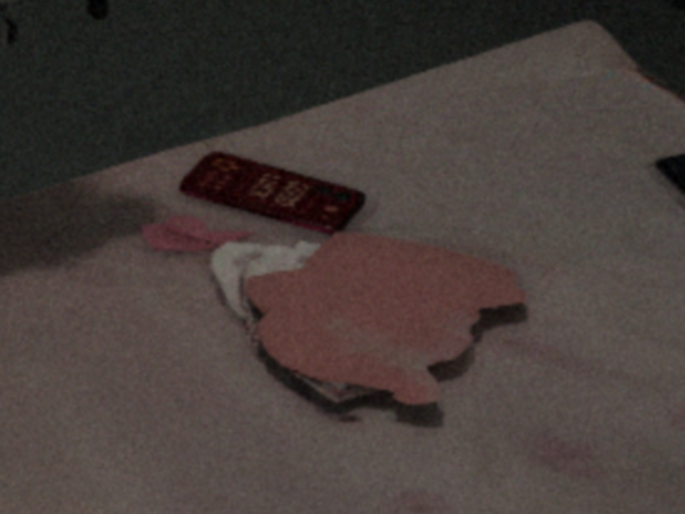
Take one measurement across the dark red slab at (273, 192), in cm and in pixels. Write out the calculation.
True size ≈ 16.6 cm
Opposite edges: (191, 170), (356, 215)
Size in the image = √((356 - 191)² + (215 - 170)²) = 171 px
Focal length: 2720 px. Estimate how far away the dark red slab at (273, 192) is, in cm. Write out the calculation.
Depth = focal length × true size / size in the image = 2720 × 16.6 / 171 = 264.0 cm
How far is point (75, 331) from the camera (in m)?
2.410
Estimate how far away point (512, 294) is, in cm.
242.2
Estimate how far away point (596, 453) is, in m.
2.292
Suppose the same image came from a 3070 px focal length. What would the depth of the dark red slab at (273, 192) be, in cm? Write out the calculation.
Depth = focal length × true size / size in the image = 3070 × 16.6 / 171 = 298.0 cm
